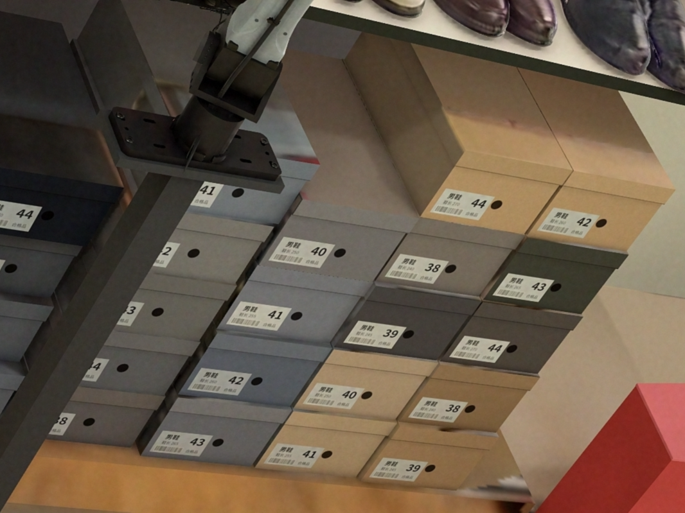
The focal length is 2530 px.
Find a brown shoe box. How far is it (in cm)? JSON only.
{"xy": [489, 197], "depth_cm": 348.3}
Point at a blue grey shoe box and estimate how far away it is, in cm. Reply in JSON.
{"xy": [223, 443], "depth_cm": 367.9}
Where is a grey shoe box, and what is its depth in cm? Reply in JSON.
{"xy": [224, 250], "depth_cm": 339.9}
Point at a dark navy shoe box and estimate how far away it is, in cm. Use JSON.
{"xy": [60, 227], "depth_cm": 331.8}
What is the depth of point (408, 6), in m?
3.205
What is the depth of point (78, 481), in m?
3.603
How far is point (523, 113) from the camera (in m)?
3.543
